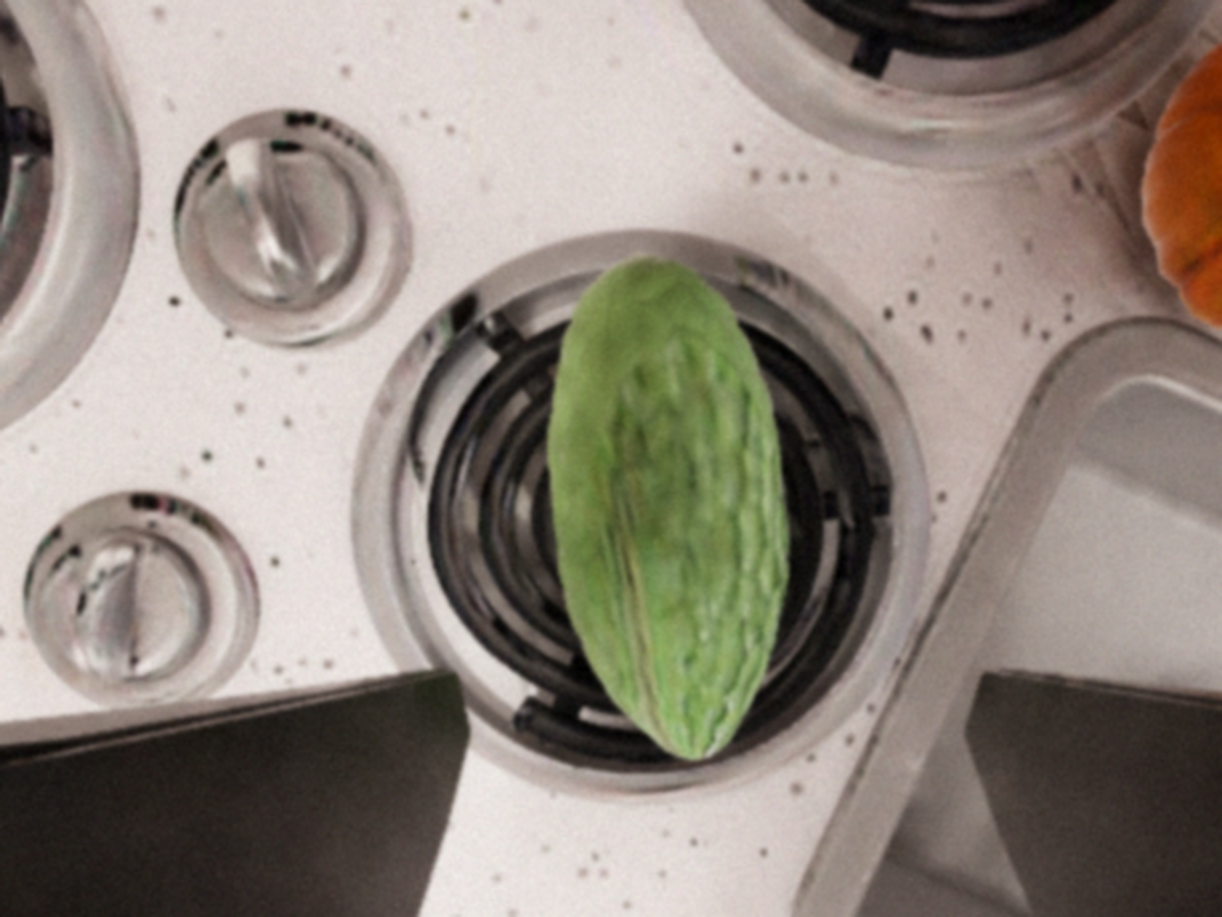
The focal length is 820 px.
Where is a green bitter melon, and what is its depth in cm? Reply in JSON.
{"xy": [652, 594], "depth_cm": 13.8}
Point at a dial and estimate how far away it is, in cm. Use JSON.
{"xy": [142, 620], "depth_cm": 18.5}
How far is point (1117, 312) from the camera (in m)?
0.191
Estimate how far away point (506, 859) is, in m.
0.201
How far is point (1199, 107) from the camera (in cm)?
15.8
